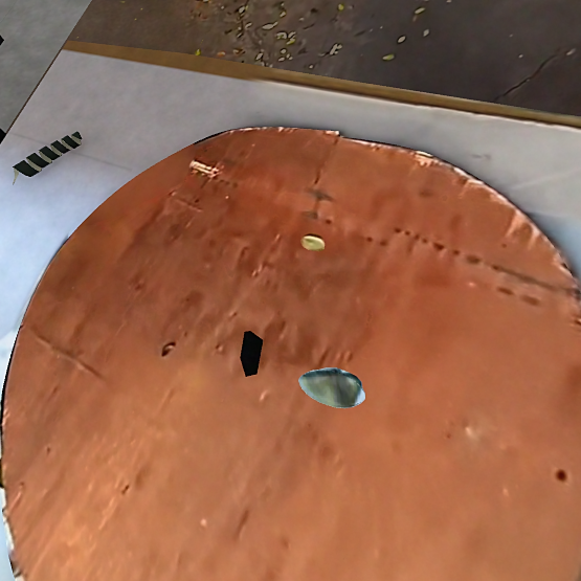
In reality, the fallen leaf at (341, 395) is 2.9 centimeters wide.
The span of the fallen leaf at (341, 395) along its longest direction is 5.1 centimeters.
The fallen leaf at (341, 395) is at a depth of 28.6 centimeters.
